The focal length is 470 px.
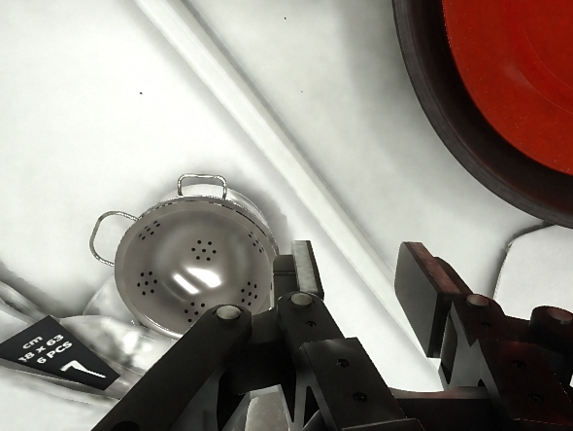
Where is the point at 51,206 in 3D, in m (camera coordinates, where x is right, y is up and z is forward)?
(-0.157, 0.006, 0.313)

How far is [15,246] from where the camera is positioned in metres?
0.324

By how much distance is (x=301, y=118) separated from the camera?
29.3 cm

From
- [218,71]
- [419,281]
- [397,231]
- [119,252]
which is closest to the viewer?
[419,281]

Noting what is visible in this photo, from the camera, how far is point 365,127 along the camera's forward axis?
29.7cm

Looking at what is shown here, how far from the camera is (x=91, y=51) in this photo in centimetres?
27.4

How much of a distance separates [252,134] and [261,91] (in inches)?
1.45

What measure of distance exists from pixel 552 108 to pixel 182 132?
0.222 m

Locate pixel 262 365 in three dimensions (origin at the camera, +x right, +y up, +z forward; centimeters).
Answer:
(-0.6, -3.6, 11.6)

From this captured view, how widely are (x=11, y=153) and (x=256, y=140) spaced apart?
161 mm

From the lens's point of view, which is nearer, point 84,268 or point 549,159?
point 549,159

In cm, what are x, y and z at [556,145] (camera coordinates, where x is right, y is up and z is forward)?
(16.0, 4.2, 28.1)

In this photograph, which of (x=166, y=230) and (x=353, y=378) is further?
(x=166, y=230)

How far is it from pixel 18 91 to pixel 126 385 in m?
0.207

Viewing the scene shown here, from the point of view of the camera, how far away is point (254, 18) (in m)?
0.268

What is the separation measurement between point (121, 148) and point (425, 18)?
198mm

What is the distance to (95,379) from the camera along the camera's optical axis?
31.7 centimetres

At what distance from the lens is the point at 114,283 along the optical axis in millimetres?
325

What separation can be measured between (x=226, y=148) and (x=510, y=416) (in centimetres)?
24.5

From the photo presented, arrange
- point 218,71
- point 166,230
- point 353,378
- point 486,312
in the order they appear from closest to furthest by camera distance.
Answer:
1. point 353,378
2. point 486,312
3. point 218,71
4. point 166,230

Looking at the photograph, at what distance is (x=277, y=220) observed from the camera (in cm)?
32.4

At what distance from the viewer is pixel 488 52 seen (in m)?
0.259

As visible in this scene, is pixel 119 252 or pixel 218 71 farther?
pixel 119 252
